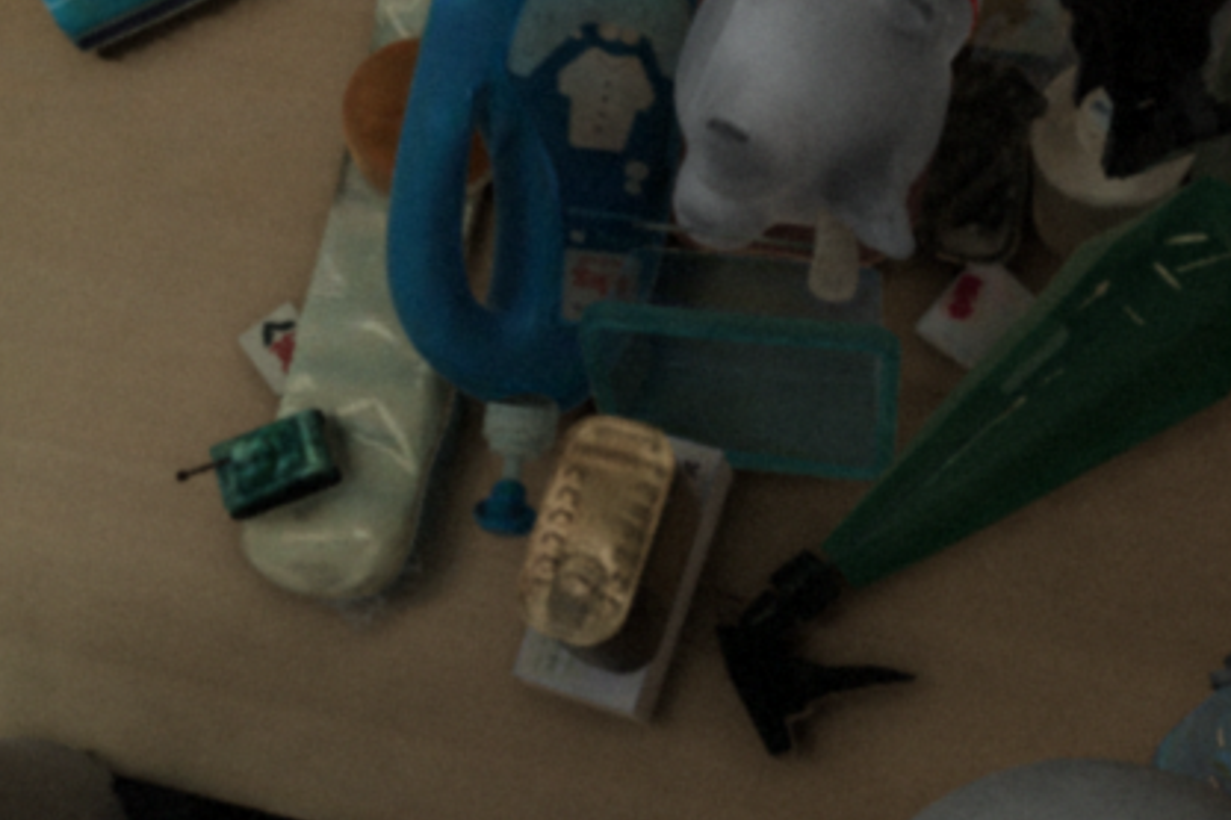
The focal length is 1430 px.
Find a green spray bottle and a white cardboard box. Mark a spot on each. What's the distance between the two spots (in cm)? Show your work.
Green spray bottle: at (1182, 346), depth ≈ 62.0 cm
White cardboard box: at (550, 671), depth ≈ 64.9 cm
Offset across the image ≈ 31.4 cm
Depth offset = 64.9 - 62.0 = 2.9 cm
Distance = √(offset across the image² + depth offset²) = √(31.4² + 2.9²) = 31.5 cm
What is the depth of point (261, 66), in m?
0.792
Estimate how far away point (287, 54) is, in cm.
79.3
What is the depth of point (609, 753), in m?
0.674
